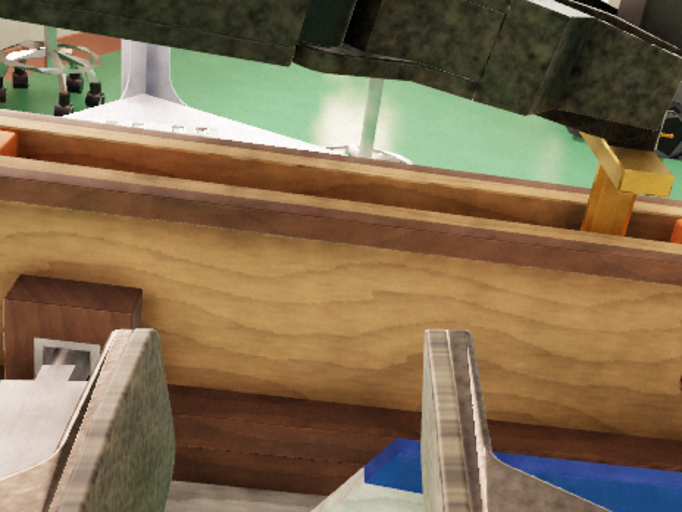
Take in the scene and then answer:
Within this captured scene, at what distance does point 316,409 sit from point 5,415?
0.062 m

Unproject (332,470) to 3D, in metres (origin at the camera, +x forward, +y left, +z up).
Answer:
(0.199, 0.002, -0.045)

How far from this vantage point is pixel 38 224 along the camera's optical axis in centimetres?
18.4

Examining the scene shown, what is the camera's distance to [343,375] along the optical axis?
0.653 ft

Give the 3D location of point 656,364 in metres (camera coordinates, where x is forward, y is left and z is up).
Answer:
(0.197, -0.066, -0.023)

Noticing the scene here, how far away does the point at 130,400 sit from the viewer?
9.0cm

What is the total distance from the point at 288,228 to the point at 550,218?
61mm

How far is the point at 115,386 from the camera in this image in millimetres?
89

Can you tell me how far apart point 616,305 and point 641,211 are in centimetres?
2.6

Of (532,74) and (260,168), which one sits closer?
(532,74)

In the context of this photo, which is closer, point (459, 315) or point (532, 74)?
point (532, 74)

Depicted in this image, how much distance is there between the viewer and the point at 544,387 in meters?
0.200

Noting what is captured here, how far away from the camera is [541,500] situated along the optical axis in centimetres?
7.6

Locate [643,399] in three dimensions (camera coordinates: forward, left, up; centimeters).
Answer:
(20.1, -6.5, -3.1)

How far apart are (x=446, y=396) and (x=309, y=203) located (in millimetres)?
101

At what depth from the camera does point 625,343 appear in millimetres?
195

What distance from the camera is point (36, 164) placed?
183 millimetres

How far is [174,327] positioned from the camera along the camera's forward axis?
0.194 meters

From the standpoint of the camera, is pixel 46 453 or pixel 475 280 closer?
pixel 46 453

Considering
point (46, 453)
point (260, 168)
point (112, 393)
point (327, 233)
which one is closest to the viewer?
point (112, 393)

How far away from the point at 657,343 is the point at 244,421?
86 mm

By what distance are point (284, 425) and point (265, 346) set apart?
17mm

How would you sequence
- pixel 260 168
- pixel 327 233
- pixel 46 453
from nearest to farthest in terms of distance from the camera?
pixel 46 453 < pixel 327 233 < pixel 260 168
